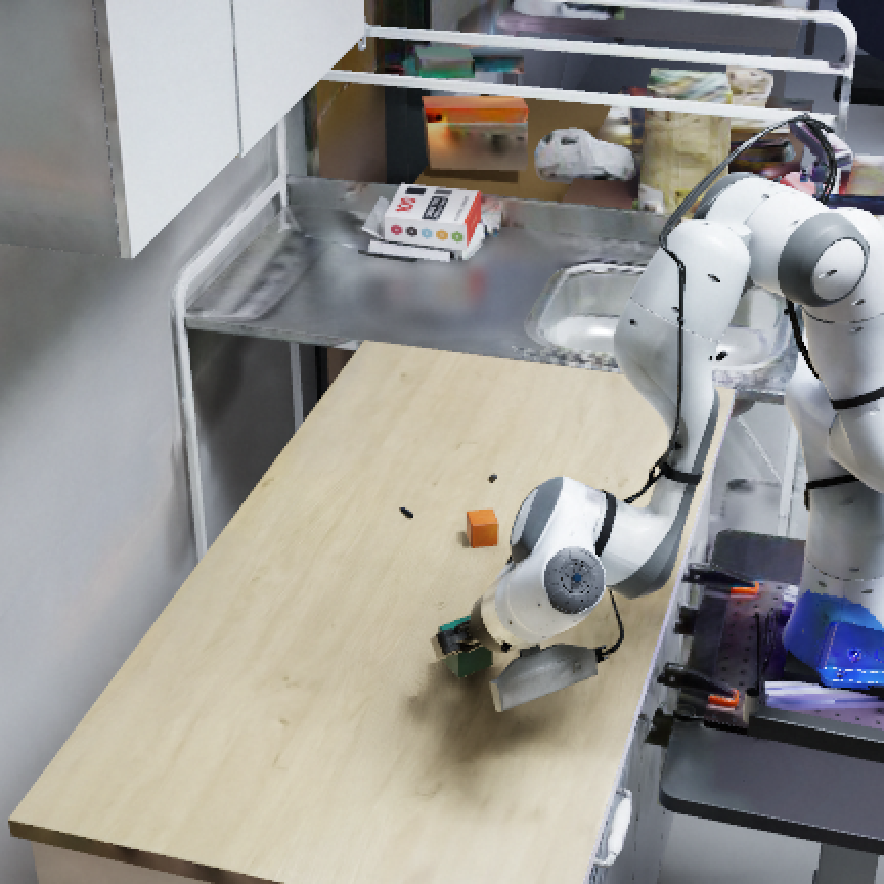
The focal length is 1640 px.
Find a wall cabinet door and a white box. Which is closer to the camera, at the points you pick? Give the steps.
Wall cabinet door: at (166, 103), depth: about 209.6 cm
White box: at (449, 219), depth: about 311.9 cm
Compare the depths: 209.6 < 311.9
Answer: wall cabinet door
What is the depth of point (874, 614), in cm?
208.2
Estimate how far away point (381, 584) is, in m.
2.247
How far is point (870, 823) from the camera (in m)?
1.959
